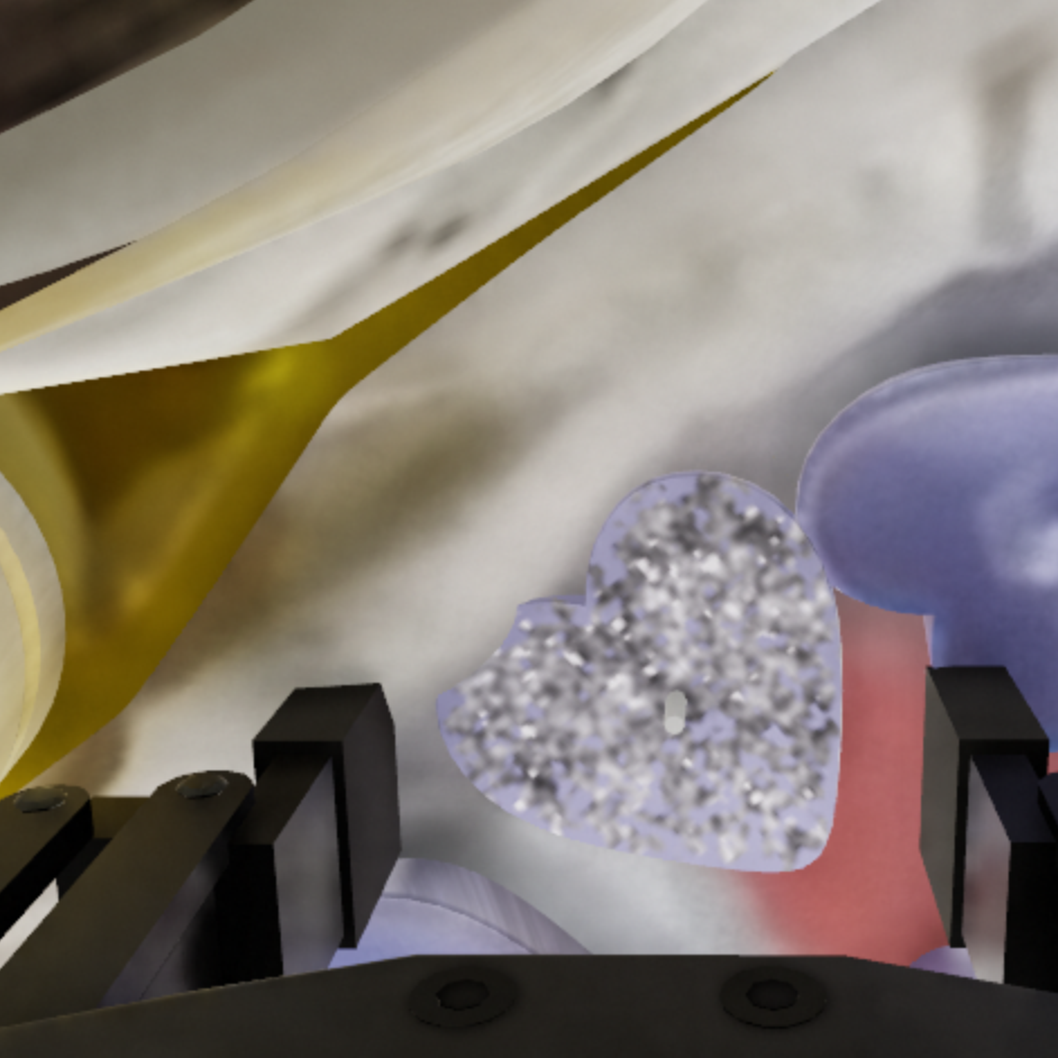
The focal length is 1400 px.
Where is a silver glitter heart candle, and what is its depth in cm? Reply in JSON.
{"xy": [728, 594], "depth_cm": 12.3}
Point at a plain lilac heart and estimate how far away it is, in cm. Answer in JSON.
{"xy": [953, 481], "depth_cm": 12.0}
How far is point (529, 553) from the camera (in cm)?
11.9
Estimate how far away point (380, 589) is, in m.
0.114
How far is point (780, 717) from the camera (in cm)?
12.5
